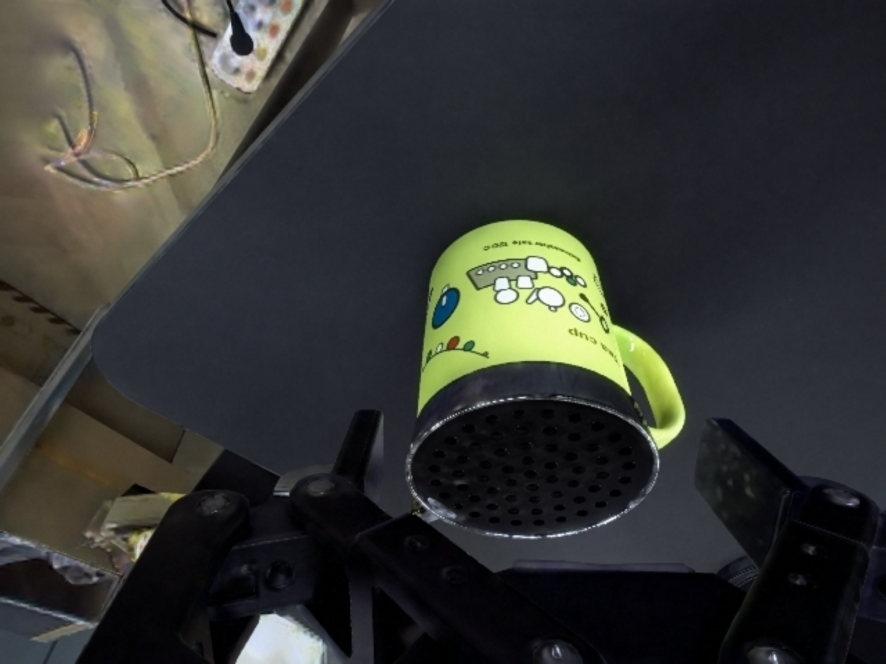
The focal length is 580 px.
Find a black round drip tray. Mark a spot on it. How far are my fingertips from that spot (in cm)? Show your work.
Where the fingertips would meet: at (532, 425), depth ≈ 16.9 cm
Black round drip tray: at (505, 453), depth ≈ 20.0 cm
Ahead = object depth − fingertip depth = 20.0 − 16.9 = 3.1 cm
Right of the fingertips ≈ -0.4 cm
Down from the fingertips ≈ 1.5 cm
Straight-line distance = √(ahead² + right² + down²) = √(3.1² + (-0.4)² + 1.5²) = 3.5 cm
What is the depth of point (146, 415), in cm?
142.0
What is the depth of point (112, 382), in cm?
35.2
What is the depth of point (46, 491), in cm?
115.4
